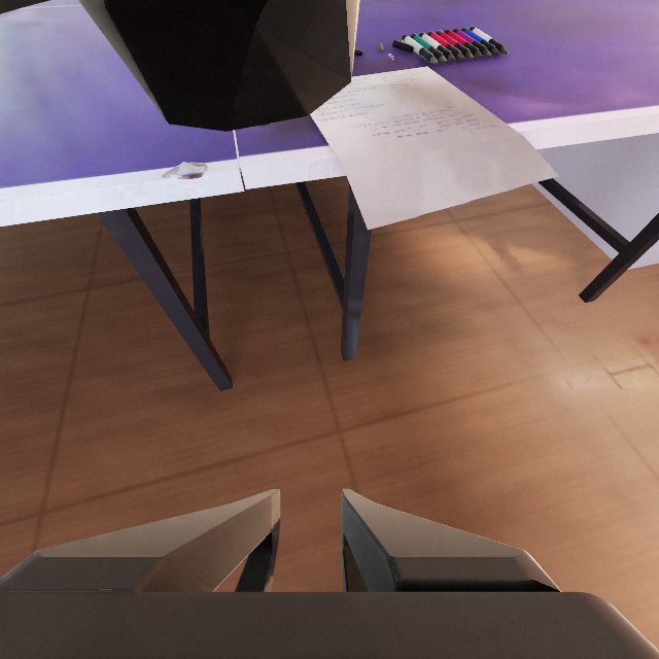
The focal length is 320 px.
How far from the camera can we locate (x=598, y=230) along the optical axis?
1.116 metres

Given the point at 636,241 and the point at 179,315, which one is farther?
the point at 636,241

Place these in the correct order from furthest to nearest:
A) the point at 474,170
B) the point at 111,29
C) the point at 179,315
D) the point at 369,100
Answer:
the point at 179,315 → the point at 369,100 → the point at 474,170 → the point at 111,29

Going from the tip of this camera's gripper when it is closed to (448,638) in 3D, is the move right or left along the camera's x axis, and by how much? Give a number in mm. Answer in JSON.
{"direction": "right", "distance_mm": 17}

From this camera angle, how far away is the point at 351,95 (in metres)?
0.430

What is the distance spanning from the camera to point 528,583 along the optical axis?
35 millimetres

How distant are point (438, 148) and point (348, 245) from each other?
0.354m

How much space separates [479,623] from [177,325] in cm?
77.8

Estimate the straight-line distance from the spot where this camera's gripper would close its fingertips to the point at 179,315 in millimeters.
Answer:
676

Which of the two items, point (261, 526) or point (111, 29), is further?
point (261, 526)

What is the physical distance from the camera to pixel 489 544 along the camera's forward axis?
0.143 feet

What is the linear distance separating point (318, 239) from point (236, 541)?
1.061 meters

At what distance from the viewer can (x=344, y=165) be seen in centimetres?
33.0

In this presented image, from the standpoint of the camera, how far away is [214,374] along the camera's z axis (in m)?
0.925

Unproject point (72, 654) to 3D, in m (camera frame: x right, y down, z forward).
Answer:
(-0.023, 0.029, 0.029)

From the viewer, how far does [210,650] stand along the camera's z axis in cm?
2.9

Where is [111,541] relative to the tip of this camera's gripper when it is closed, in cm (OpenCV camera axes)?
(-2.5, -3.1, -6.3)

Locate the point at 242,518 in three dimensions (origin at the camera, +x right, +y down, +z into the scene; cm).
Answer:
(-1.8, 3.9, 6.6)

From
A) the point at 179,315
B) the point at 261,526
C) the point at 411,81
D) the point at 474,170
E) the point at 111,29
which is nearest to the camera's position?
the point at 111,29

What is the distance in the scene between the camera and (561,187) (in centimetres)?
123.5

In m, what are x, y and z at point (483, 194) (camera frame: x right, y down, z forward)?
(0.156, -0.138, 0.325)

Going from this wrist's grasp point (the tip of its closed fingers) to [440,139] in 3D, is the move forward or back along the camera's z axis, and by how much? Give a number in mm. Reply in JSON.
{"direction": "forward", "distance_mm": 252}

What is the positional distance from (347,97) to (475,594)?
51.8 centimetres

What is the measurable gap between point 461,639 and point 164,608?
0.095 feet

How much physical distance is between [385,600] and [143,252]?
2.080 feet

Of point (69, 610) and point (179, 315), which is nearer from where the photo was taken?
point (69, 610)

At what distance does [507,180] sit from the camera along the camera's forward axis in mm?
333
